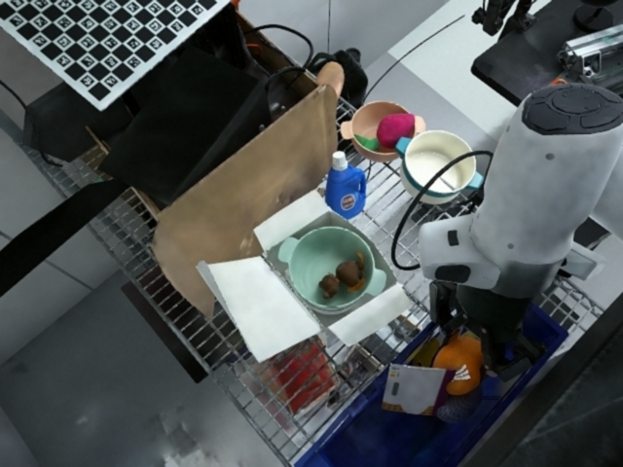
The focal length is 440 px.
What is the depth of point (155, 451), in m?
1.30
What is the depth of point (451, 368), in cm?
53.0
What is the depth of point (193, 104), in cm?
56.3
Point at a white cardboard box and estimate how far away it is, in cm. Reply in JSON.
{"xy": [260, 324], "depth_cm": 52.6}
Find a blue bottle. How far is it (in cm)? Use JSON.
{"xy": [344, 183], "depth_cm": 72.3}
